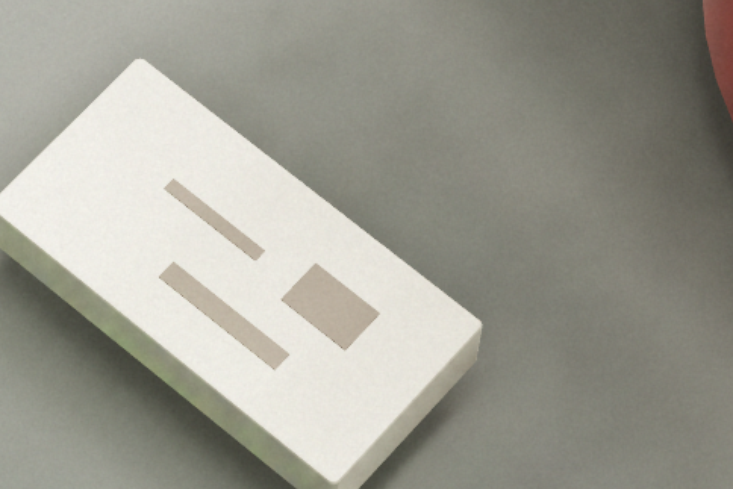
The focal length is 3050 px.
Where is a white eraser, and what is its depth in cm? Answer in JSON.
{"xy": [108, 203], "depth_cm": 39.9}
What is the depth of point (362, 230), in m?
0.397
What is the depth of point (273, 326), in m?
0.392
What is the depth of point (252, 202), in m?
0.399
